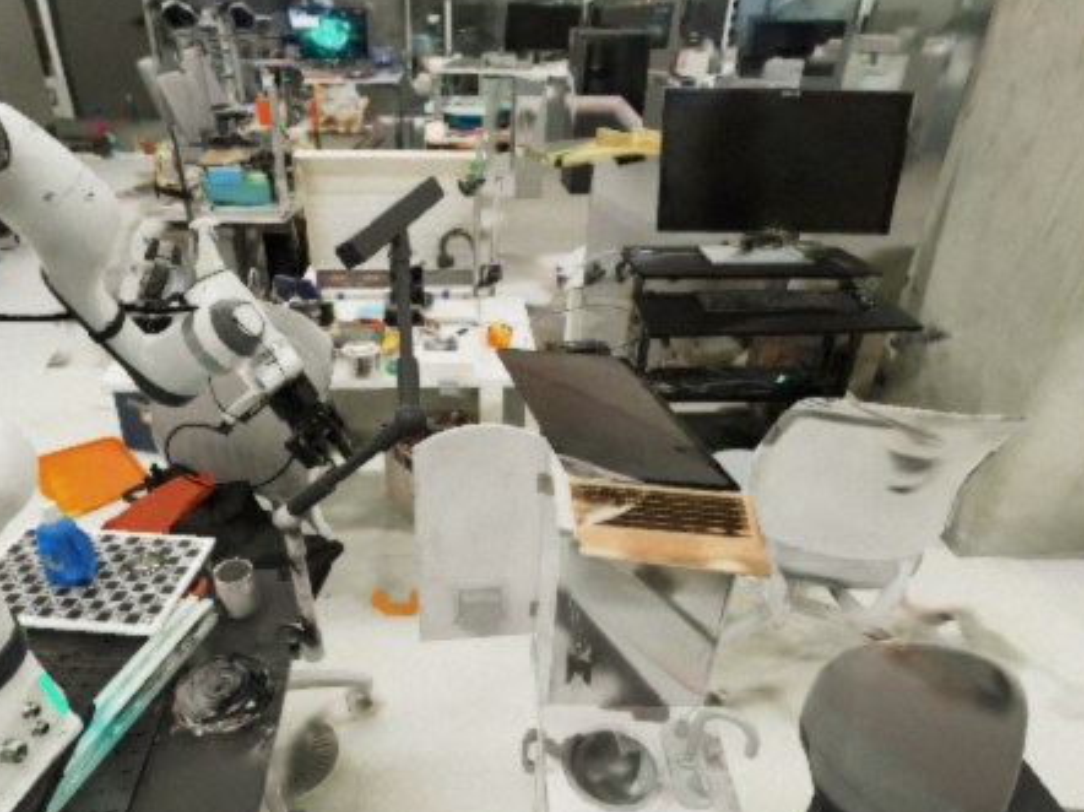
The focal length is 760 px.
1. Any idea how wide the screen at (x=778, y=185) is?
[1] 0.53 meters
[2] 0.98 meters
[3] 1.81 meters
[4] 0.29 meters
1
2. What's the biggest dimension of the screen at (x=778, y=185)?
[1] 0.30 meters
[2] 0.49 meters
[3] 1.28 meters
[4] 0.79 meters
4
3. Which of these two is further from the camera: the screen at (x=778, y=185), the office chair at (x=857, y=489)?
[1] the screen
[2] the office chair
1
